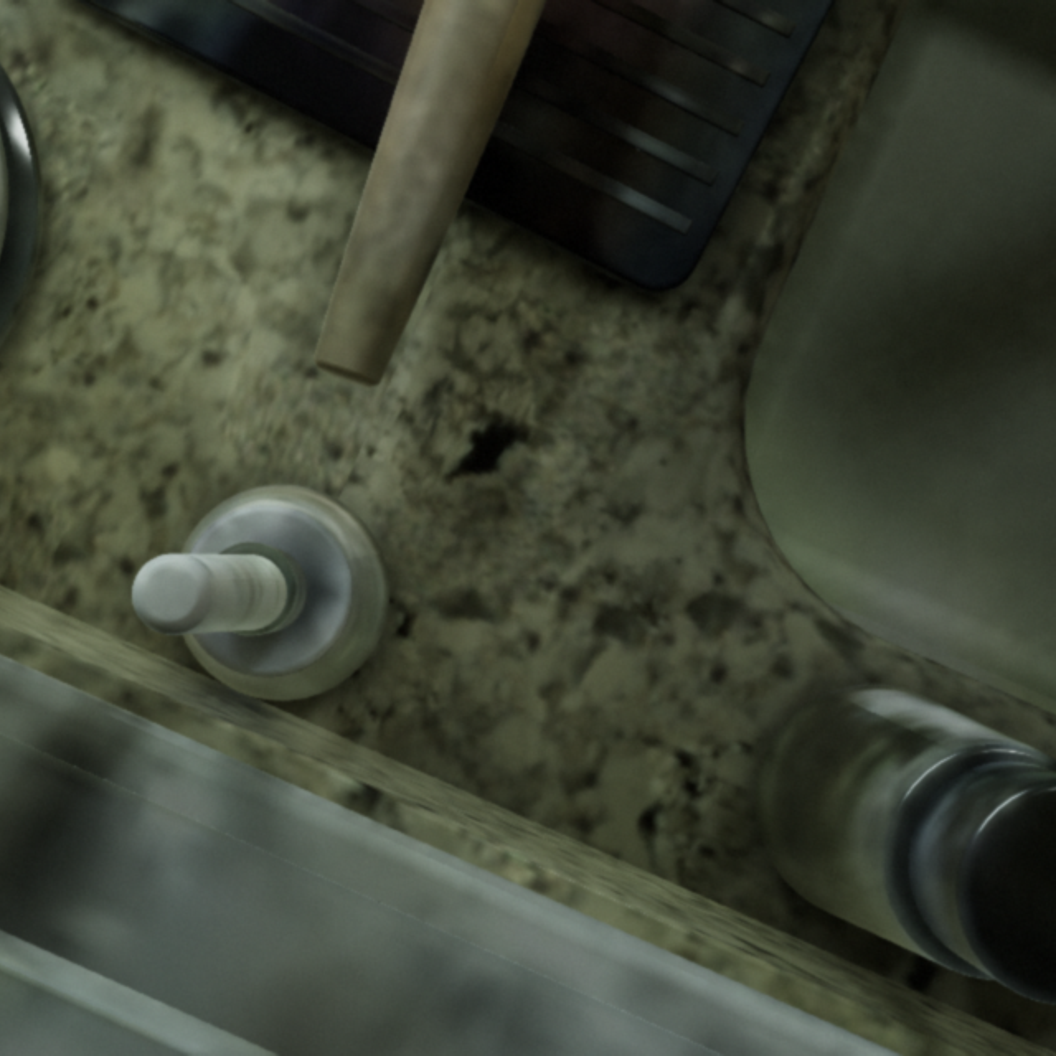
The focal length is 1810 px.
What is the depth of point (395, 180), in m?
0.576
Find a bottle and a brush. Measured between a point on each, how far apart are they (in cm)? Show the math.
Bottle: pixel (847, 776), depth ≈ 52.1 cm
Brush: pixel (284, 616), depth ≈ 50.5 cm
Difference across the image ≈ 16.8 cm
Depth difference = 52.1 - 50.5 = 1.6 cm
Total distance = √(difference across the image² + depth difference²) = √(16.8² + 1.6²) = 16.9 cm
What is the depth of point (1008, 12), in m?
0.863
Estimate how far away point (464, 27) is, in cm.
57.4
